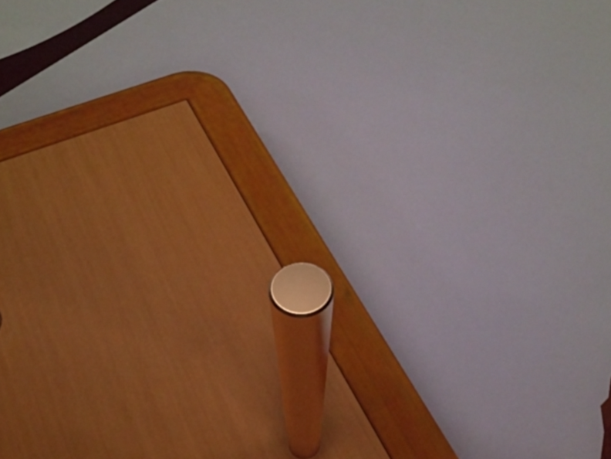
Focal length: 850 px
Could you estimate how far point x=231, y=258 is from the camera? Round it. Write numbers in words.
fifteen centimetres
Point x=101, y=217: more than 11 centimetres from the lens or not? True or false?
true
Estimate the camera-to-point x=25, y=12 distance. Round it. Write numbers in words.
twenty-two centimetres
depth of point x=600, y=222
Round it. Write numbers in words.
eighteen centimetres
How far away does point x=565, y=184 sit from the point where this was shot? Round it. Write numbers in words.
nineteen centimetres
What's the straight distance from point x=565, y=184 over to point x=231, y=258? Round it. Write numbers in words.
eight centimetres
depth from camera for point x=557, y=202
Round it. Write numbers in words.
eighteen centimetres
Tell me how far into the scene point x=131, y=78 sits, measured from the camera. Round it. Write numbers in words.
twenty-one centimetres
